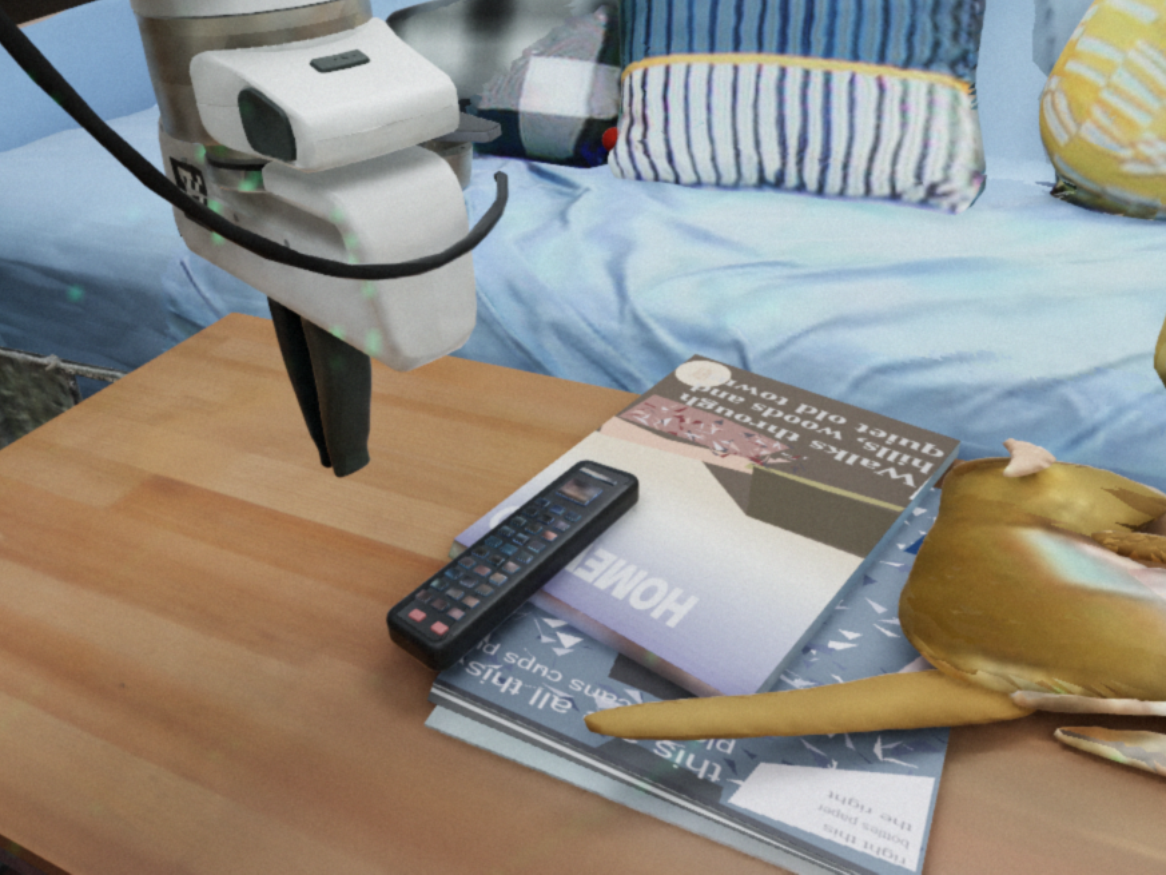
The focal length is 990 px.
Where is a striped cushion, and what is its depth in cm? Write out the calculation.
Pixel: (831, 34)
Opposite edges: (618, 3), (981, 36)
Apparent size = √((981 - 618)² + (36 - 3)²) = 364 px
True size ≈ 43.2 cm
Depth = focal length · true size / apparent size = 990 · 43.2 / 364 = 117.5 cm
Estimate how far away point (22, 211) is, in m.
1.369
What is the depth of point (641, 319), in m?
0.993
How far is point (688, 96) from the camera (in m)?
1.198
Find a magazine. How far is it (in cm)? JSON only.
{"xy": [715, 552], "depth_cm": 55.3}
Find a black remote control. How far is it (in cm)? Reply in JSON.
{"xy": [553, 512], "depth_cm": 56.1}
